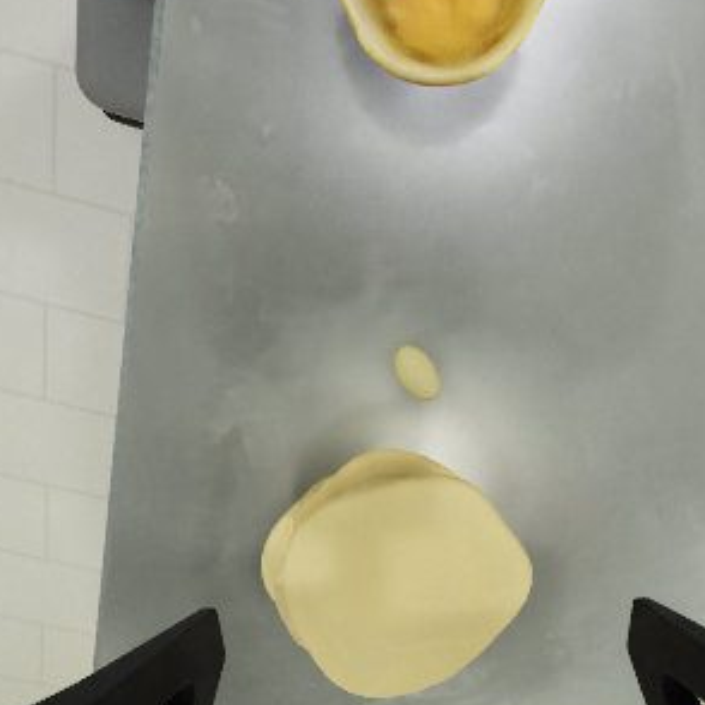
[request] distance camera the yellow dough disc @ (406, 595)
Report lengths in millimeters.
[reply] 144 mm
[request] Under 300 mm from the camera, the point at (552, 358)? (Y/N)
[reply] Y
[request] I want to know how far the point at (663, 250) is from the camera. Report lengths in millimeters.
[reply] 149 mm
